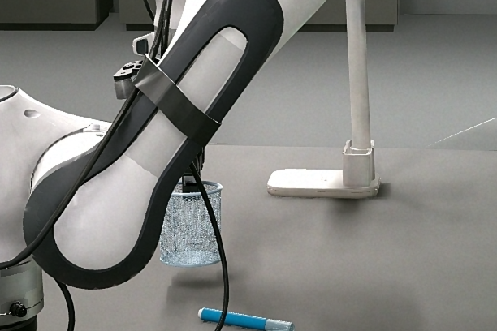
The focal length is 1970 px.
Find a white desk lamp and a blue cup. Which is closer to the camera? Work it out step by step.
White desk lamp: pixel (363, 182), depth: about 302.2 cm
Blue cup: pixel (203, 260), depth: about 259.1 cm
Compare the depths: 259.1 < 302.2
Answer: blue cup
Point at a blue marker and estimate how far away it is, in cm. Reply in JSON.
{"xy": [234, 318], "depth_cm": 244.3}
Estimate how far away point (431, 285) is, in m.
2.60
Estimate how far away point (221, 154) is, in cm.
330.9
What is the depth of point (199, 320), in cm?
247.4
